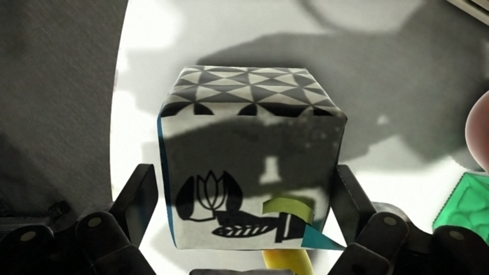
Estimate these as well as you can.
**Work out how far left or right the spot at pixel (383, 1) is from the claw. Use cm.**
From here, 8 cm to the right.

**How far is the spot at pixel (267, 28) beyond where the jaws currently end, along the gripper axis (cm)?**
Approx. 6 cm.

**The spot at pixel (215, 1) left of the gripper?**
yes

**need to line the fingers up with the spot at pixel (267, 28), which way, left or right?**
From what I can see, right.

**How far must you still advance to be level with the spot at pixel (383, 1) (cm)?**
6 cm more.

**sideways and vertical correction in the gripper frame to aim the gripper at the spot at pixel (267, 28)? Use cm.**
The gripper should go 2 cm to the right and 6 cm up.

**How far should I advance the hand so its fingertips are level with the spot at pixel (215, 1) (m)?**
It's 0.06 m.

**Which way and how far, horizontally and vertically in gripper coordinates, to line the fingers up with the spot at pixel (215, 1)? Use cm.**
The in-plane displacement from the gripper axis to the spot at pixel (215, 1) amounts to 2 cm to the left and 8 cm up.

